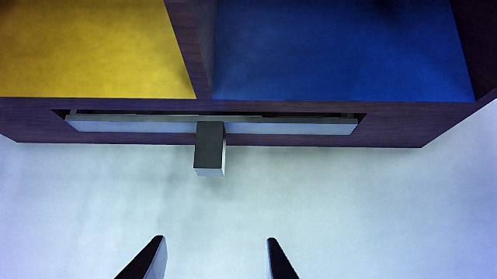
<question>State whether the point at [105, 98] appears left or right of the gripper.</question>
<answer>Left</answer>
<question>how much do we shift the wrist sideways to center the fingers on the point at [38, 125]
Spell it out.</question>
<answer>Nine centimetres left</answer>
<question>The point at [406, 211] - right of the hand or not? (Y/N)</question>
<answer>Y</answer>
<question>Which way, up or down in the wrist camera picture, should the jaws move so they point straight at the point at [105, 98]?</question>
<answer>Up</answer>
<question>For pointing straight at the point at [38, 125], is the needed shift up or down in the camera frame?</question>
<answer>Up</answer>
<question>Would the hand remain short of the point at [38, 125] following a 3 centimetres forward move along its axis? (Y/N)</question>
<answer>Y</answer>
